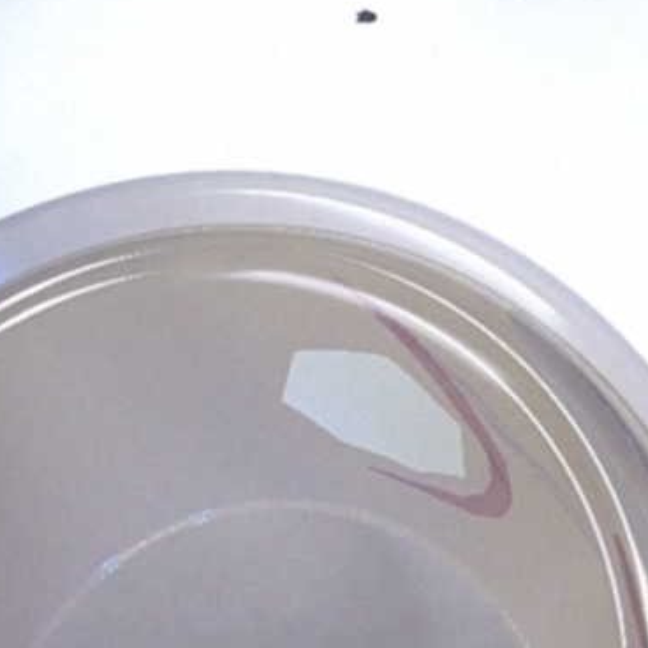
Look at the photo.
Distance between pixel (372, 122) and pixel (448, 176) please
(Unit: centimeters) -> It comes to 2.2 cm.
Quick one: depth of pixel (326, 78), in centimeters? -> It's roughly 24.3 cm from the lens.
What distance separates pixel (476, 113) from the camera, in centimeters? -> I'd say 23.7 cm.
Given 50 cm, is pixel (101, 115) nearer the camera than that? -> yes
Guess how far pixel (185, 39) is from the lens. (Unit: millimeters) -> About 250 mm from the camera.
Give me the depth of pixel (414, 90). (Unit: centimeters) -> The depth is 24.1 cm.
